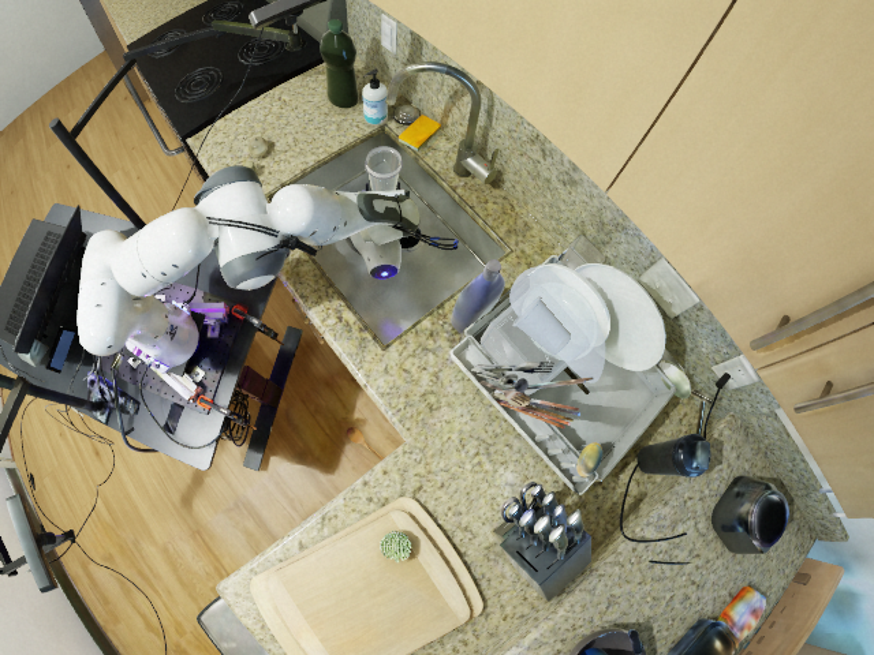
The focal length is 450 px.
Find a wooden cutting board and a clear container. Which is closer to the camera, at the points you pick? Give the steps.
Wooden cutting board: at (269, 606), depth ≈ 79.6 cm
Clear container: at (385, 161), depth ≈ 123.6 cm
Depths: 79.6 < 123.6
Closer: wooden cutting board
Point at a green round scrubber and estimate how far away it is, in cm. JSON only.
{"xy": [389, 545], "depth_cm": 81.5}
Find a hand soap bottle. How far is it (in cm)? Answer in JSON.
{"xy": [380, 111], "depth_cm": 114.9}
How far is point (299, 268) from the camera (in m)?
1.05
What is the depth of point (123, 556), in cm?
148.7
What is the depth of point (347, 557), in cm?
83.4
